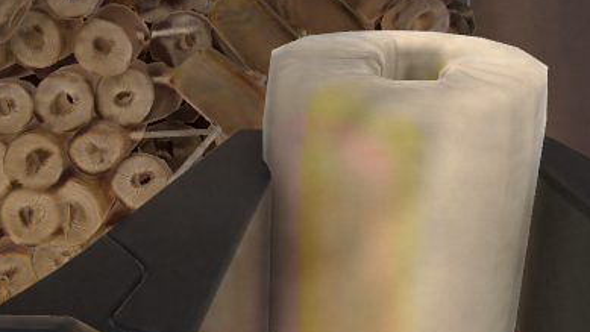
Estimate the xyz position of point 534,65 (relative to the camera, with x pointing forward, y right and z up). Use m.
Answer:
(0.094, 0.022, 0.009)

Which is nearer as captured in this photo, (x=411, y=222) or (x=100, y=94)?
(x=411, y=222)

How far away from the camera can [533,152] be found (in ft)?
0.295

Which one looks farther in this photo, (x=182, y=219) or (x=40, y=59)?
(x=40, y=59)

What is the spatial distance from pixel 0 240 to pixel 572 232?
11.82 inches

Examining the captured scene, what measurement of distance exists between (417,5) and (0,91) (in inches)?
5.67

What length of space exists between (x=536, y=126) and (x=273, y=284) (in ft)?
0.094

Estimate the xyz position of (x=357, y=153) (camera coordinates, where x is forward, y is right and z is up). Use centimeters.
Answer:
(8.4, 0.5, 0.1)

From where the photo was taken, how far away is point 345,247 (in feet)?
0.287

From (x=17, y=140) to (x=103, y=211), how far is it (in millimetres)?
37

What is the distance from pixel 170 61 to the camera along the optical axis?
344 millimetres

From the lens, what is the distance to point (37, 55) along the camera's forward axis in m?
0.321

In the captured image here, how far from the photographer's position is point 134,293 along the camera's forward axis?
68mm

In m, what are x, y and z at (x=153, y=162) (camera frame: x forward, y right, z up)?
(0.335, -0.047, 0.001)

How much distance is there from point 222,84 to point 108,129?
4.2 cm

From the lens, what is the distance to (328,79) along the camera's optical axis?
0.281 feet

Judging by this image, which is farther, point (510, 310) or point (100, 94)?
point (100, 94)

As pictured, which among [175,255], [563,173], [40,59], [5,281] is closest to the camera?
[175,255]

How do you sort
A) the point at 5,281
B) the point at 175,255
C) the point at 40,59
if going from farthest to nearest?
the point at 5,281 → the point at 40,59 → the point at 175,255

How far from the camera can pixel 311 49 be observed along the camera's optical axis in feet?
0.317

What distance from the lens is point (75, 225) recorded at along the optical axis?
1.079 feet

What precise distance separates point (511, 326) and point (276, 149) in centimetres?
3.0

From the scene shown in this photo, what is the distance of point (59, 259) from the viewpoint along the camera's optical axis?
1.176 ft
